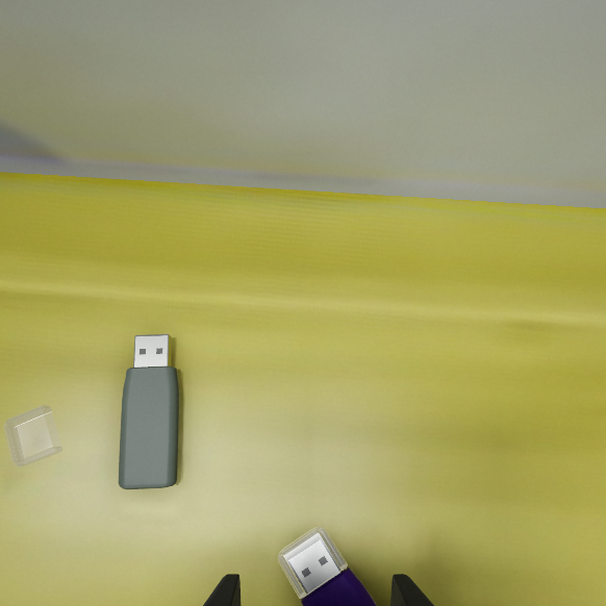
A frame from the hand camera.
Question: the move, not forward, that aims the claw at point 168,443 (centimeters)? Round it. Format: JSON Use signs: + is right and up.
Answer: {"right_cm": -5, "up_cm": 0}

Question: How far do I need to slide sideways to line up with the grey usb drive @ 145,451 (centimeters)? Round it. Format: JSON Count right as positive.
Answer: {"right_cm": -5}

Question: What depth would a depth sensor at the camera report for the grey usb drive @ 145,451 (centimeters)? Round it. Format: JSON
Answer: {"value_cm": 17}

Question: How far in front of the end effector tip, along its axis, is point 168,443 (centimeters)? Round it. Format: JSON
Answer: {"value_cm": 6}

